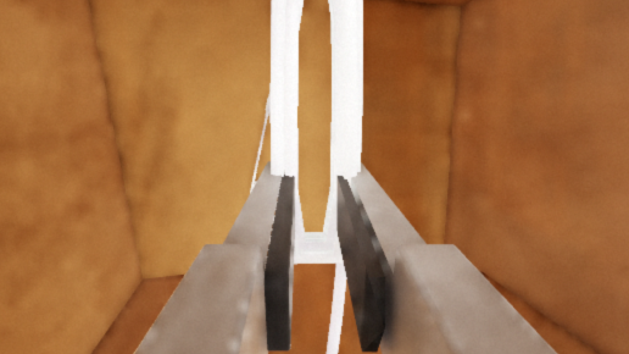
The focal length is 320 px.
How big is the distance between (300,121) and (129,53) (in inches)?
9.46

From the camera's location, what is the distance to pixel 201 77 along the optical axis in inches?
16.80

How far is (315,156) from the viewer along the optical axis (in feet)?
1.56

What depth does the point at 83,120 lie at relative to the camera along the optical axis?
348 mm

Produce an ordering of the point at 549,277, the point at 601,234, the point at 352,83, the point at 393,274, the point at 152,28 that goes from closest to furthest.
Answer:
1. the point at 393,274
2. the point at 352,83
3. the point at 601,234
4. the point at 549,277
5. the point at 152,28

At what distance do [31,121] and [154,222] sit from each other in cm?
21.9

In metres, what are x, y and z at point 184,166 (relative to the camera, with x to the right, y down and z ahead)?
(-0.186, -0.015, 0.444)

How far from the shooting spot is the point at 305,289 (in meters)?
0.42

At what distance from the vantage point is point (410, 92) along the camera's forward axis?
1.578 feet

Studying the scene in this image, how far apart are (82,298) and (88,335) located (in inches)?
1.56

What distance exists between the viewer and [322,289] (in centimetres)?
41.8

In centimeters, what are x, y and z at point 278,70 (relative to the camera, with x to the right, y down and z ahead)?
(-0.8, -2.3, 7.0)

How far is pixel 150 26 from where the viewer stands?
0.41 meters

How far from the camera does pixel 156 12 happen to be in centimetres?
40.3

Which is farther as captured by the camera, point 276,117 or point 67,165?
point 67,165

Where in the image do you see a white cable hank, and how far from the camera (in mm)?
(349,0), 68 mm

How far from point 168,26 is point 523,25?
16.63 inches

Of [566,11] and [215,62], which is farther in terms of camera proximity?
[215,62]
